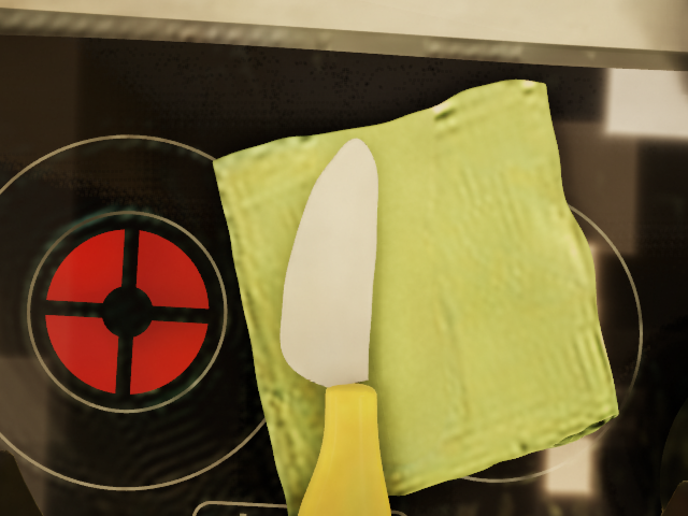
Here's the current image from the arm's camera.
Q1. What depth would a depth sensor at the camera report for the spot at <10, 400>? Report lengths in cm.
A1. 17.0 centimeters

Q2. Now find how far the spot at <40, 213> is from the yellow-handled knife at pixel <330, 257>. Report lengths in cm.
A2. 9.1 centimeters

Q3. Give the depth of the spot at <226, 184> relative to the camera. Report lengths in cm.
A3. 16.0 centimeters

